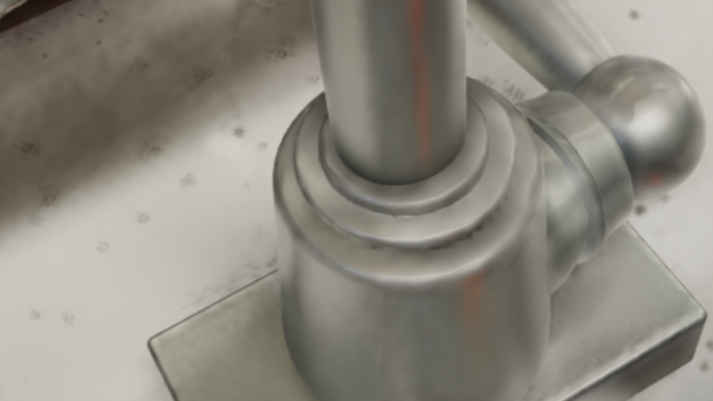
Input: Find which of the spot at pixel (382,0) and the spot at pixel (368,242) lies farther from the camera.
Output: The spot at pixel (368,242), I'd say.
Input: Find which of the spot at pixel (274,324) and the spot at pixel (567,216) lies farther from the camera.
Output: The spot at pixel (274,324), I'd say.
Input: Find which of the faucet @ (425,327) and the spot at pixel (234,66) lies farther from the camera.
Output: The spot at pixel (234,66), I'd say.
